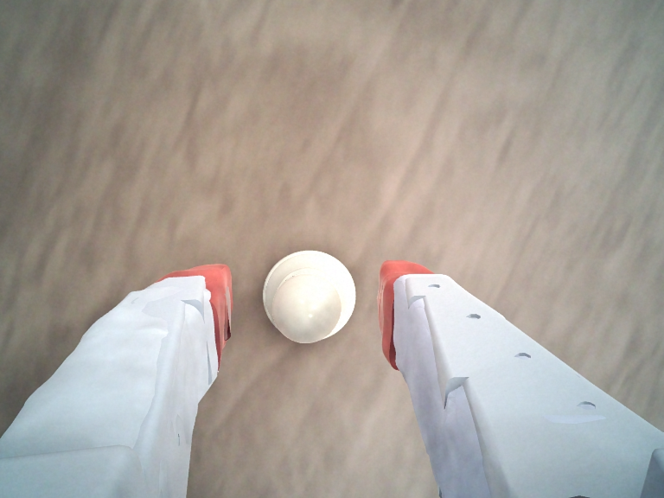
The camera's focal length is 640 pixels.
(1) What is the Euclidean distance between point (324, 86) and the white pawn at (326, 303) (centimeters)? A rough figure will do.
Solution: 5 cm
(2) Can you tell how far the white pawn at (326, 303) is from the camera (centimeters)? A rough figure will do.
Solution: 11 cm
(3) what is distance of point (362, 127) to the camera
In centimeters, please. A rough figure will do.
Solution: 14 cm
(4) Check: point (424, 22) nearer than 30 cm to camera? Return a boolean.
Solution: true
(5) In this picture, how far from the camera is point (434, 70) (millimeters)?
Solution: 140 mm
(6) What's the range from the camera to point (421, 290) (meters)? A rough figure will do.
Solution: 0.09 m
